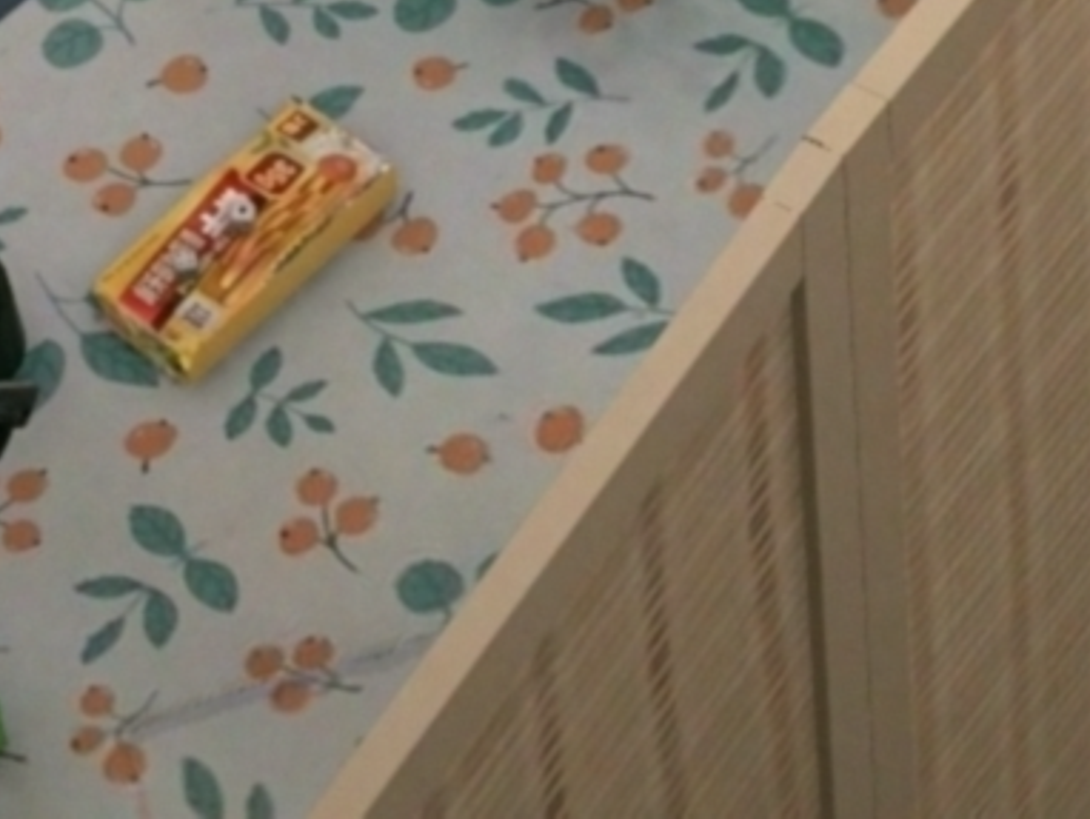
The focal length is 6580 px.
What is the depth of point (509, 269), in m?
3.282
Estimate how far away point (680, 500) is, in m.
2.104
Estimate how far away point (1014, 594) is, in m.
2.434
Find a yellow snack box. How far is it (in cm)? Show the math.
Pixel: (343, 181)
Endpoints: (131, 343), (354, 137)
Size in the image = sqrt((354 - 131)^2 + (343 - 137)^2) = 304 px
Physical size ≈ 15.8 cm
Depth = focal length * physical size / size in the image = 6580 * 15.8 / 304 = 342.0 cm
